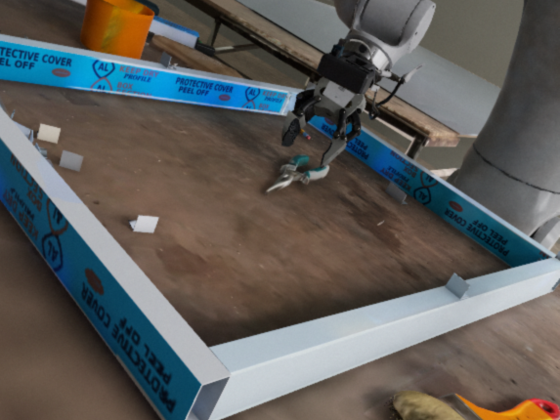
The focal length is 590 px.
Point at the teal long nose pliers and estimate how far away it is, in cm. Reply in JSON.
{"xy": [281, 180], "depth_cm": 82.8}
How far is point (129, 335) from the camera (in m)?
0.407
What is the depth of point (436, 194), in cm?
101.4
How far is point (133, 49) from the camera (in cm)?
103.3
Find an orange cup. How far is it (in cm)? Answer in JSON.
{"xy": [111, 34], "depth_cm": 100.1}
